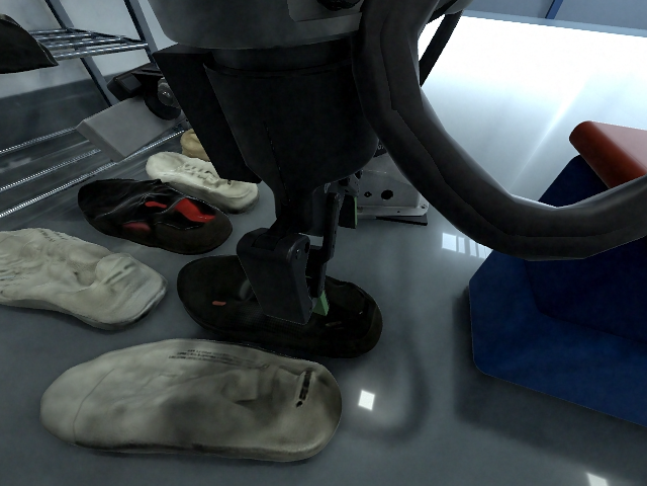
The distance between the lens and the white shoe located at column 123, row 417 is 0.217 metres.
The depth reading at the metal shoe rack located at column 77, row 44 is 0.458 metres.
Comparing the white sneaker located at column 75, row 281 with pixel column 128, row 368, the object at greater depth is the white sneaker located at column 75, row 281.
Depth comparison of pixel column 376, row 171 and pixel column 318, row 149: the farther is pixel column 376, row 171.
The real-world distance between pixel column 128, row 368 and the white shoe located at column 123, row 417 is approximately 0.064 metres.
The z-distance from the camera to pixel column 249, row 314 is 0.285 metres.
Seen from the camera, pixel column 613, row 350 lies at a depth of 0.156 metres.
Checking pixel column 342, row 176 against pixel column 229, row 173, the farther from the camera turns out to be pixel column 229, row 173.
